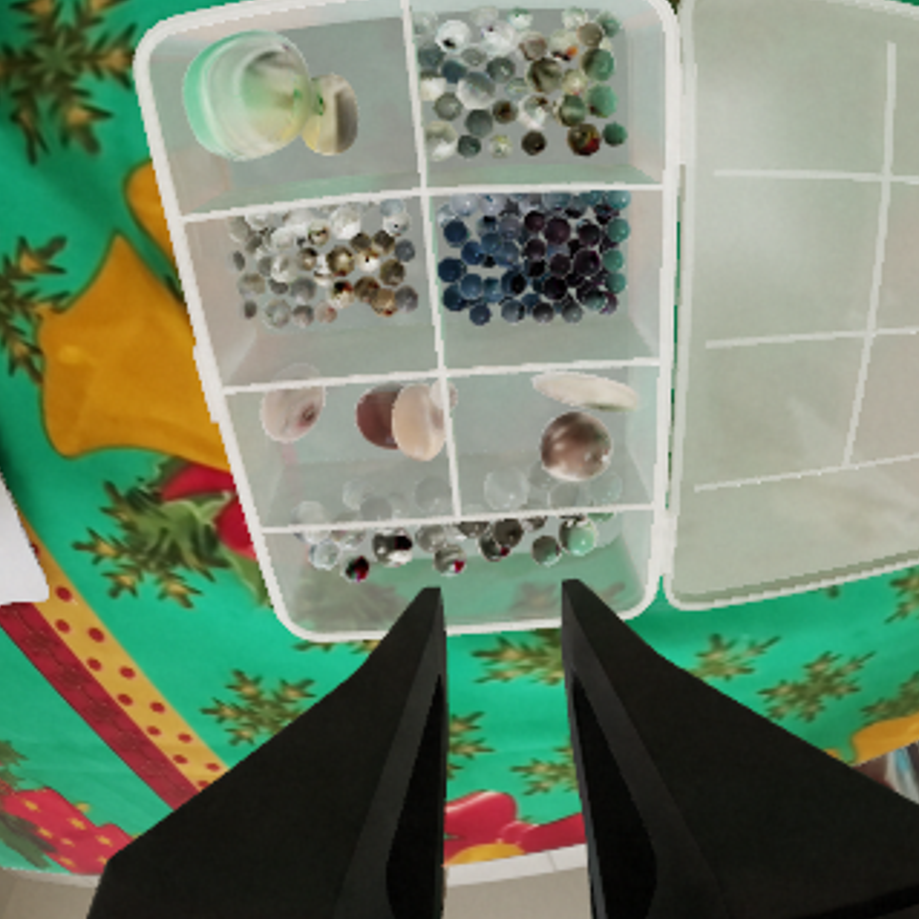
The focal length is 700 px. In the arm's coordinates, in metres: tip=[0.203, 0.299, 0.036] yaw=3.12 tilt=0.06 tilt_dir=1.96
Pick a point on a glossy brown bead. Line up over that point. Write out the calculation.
Glossy brown bead: at (574, 453)
Going straight down, the gripper lands at: (485, 441)
Error right in the image ≈ 0.019 m
Error up in the image ≈ 0.004 m
Image right, in the arm's axes = (cos(yaw), sin(yaw)) = (cos(3.12), sin(3.12)) = (-1.000, 0.022)
Image up, in the arm's axes = (-sin(yaw), cos(yaw)) = (-0.022, -1.000)
Move = error right × image right + error up × image up = 0.019 × (-1.000, 0.022) + 0.004 × (-0.022, -1.000) = (-0.019, -0.004) m
Target = tip + move = (0.203, 0.299) + (-0.019, -0.004) = (0.184, 0.295) m
Length of the move = √((-0.019)² + (-0.004)²) = 0.019 m
Lined up before the move (within 0.02 m)? 0.019 < 0.02, so yes
